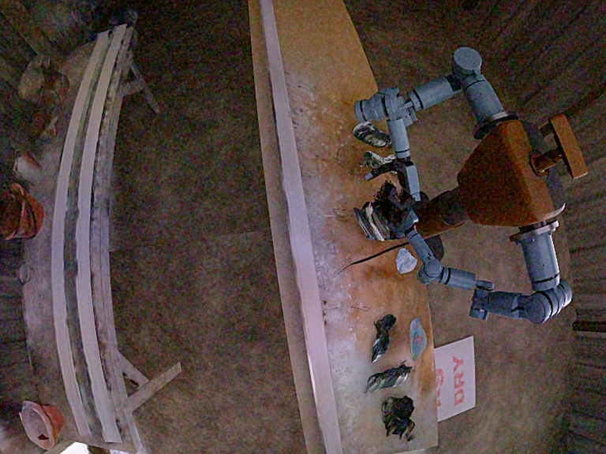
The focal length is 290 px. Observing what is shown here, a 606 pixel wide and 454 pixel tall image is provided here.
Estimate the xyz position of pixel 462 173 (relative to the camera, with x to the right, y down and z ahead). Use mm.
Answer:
(521, -176, 826)

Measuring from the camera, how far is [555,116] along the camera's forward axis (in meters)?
0.443

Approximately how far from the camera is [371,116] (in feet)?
2.344

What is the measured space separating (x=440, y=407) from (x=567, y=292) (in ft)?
5.163

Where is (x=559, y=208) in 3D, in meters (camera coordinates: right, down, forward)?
(0.700, -0.051, 0.565)

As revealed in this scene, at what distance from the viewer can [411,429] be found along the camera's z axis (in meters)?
0.914

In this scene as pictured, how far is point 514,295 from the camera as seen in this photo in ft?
2.277

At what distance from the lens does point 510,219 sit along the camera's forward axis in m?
0.653

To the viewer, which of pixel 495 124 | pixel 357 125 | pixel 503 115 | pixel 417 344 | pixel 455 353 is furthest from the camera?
pixel 455 353

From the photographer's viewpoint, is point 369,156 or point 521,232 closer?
point 521,232

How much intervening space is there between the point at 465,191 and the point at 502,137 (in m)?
0.251

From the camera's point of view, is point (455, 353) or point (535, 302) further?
point (455, 353)

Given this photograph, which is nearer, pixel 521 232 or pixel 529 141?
pixel 529 141

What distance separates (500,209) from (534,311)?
0.316 metres

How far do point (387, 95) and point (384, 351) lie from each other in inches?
33.77

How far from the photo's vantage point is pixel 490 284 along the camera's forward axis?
33.91 inches

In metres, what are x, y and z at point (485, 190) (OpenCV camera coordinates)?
(0.541, -0.109, 0.728)

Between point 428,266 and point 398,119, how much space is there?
19.33 inches

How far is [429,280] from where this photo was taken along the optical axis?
91.7 cm

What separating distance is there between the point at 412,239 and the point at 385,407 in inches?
25.94

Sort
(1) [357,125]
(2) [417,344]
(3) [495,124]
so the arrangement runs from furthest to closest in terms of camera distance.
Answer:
1. (1) [357,125]
2. (2) [417,344]
3. (3) [495,124]

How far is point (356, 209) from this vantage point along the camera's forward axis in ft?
3.292

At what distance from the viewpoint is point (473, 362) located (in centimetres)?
173.9
